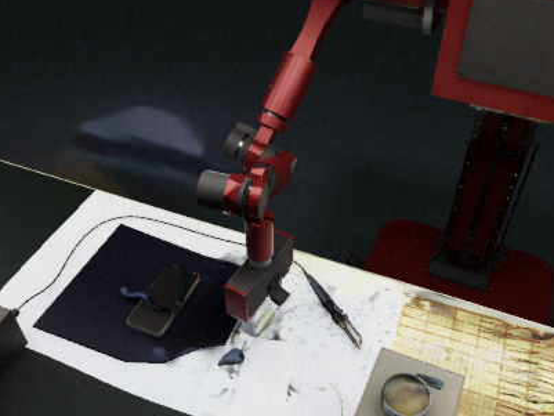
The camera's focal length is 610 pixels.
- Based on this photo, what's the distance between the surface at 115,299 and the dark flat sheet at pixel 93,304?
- 4.3 cm
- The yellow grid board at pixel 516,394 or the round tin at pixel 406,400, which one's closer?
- the round tin
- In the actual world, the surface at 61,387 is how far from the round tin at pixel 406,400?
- 62.1 cm
